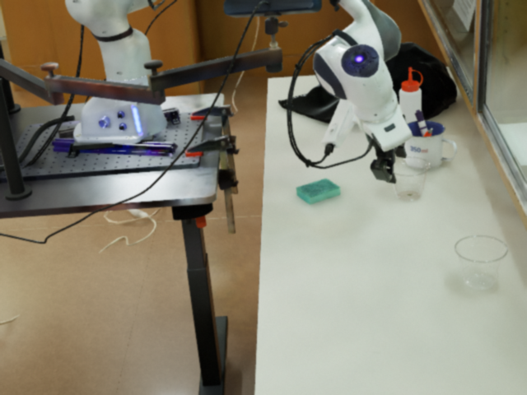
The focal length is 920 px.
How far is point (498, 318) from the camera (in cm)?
161.5
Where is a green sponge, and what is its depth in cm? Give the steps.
Pixel: (307, 195)
Endpoints: (298, 197), (338, 185)
Size in pixels = sqrt((338 - 298)^2 + (197 - 185)^2) = 42 px
True size ≈ 9.3 cm
Depth = focal length * true size / size in pixels = 920 * 9.3 / 42 = 203.7 cm
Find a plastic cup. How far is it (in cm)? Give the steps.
Pixel: (476, 267)
Endpoints: (481, 235), (481, 289)
Size in pixels = 289 - 235 = 54 px
True size ≈ 10.4 cm
Depth = focal length * true size / size in pixels = 920 * 10.4 / 54 = 177.2 cm
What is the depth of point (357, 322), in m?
1.636
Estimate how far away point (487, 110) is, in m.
2.099
